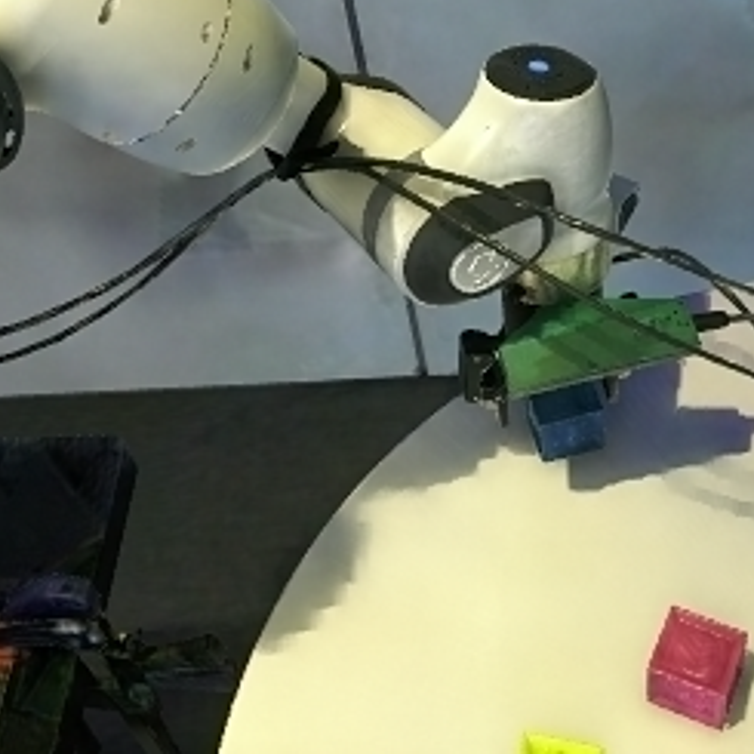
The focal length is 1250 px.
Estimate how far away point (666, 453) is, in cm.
102.4
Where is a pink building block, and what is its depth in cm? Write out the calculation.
Position in the image: (709, 681)
Opposite edges: (679, 713), (713, 621)
Size in the image = √((713 − 679)² + (713 − 621)²) = 98 px
Physical size ≈ 7.2 cm
Depth = focal length × physical size / size in the image = 1250 × 7.2 / 98 = 91.8 cm
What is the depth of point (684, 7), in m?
1.484
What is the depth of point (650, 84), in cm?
157.3
